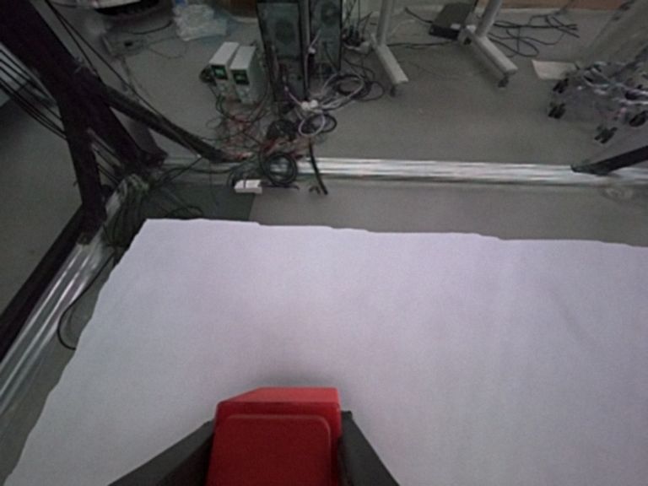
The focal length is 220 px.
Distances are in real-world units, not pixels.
[request] Quick check: how far is the spot at pixel (579, 325) from the spot at pixel (505, 311)? Roughly is fine.
[reply] 4cm.
[request] Depth estimate for the spot at pixel (256, 243), please. Roughly is fine.
[reply] 14cm.
[request] From where this photo was taken, how far away is the spot at pixel (505, 311)? Roughly is fine.
[reply] 12cm.
